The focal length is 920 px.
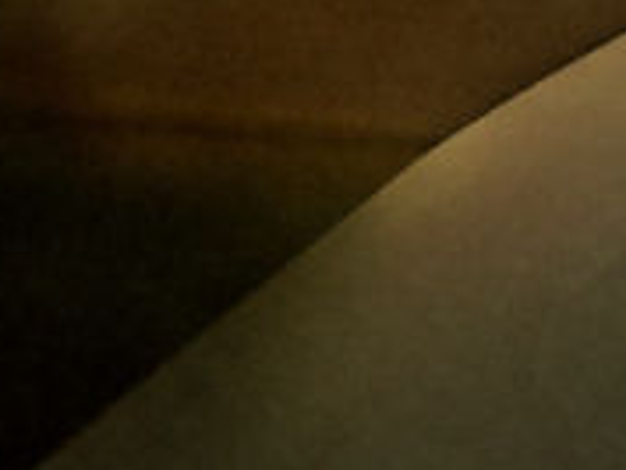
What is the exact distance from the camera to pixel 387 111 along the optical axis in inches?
39.32

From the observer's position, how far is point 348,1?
97.5 cm

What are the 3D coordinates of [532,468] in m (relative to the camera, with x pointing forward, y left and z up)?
(0.143, -0.035, -0.037)

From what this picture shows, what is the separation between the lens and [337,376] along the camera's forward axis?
264 mm

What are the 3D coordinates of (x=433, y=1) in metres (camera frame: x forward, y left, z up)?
(0.933, -0.123, 0.239)

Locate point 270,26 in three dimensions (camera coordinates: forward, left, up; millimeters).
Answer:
(1025, 40, 225)

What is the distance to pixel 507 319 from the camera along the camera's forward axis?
22.0 cm

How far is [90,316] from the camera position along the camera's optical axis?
1.287 m

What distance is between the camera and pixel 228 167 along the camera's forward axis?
1114 millimetres

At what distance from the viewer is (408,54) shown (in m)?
0.965

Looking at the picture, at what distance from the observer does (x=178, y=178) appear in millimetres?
1149

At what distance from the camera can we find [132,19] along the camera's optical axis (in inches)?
43.25
